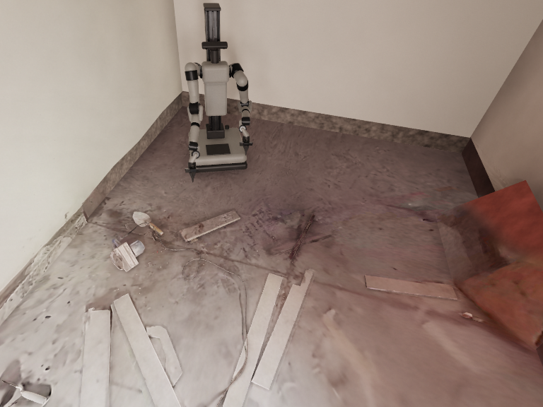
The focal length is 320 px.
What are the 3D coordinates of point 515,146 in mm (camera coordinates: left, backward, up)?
(-1788, -2546, 420)

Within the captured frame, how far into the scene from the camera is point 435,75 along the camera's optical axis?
9.656ft

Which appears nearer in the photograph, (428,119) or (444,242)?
(444,242)

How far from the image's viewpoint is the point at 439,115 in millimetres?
3176

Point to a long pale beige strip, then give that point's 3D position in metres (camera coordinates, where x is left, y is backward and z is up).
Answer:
(254, 334), at (0.102, -1.815, -0.735)

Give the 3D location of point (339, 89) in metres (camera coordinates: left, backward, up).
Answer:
(-0.642, -3.170, 1.094)

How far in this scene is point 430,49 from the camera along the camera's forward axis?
281.3cm

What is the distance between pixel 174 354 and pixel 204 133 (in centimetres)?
188.9

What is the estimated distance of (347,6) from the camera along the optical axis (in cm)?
269.8

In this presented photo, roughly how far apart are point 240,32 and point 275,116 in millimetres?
887

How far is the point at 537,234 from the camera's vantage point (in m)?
2.077

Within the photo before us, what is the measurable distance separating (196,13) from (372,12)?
1.536m

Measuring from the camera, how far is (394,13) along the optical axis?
8.804ft

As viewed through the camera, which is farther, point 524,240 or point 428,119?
point 428,119

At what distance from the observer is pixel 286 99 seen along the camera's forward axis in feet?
10.946

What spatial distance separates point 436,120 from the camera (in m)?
3.212

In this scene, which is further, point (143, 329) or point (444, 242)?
point (444, 242)

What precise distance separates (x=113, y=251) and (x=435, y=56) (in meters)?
2.951
